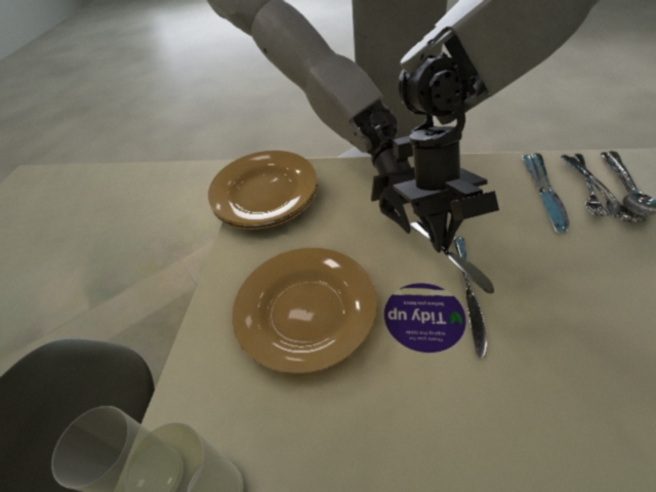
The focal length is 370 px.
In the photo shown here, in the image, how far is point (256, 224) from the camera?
0.694 m

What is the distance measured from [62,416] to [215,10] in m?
0.895

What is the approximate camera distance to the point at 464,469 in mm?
433

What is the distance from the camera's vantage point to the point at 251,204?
2.502ft

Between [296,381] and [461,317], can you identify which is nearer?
[296,381]

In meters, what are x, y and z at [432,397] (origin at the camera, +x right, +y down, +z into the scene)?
(0.136, 0.198, 0.491)

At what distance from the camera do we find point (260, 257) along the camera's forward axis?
685 millimetres

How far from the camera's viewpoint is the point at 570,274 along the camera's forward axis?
1.941 ft

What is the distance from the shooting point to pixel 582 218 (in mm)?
664

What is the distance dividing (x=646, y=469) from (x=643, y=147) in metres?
2.057

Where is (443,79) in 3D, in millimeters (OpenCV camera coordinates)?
(124, -179, 403)

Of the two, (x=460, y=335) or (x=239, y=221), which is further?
(x=239, y=221)

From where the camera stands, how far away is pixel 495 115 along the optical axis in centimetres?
221.3

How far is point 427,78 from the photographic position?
0.410m

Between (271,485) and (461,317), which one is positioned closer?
(271,485)

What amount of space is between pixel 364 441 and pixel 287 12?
72.3 centimetres

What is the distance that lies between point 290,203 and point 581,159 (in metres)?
0.595

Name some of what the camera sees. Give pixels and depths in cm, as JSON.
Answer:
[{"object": "silver knife", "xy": [469, 269], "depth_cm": 47.8}, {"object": "tan plate", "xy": [328, 311], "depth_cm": 58.8}, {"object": "silver fork", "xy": [566, 158], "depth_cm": 75.2}]
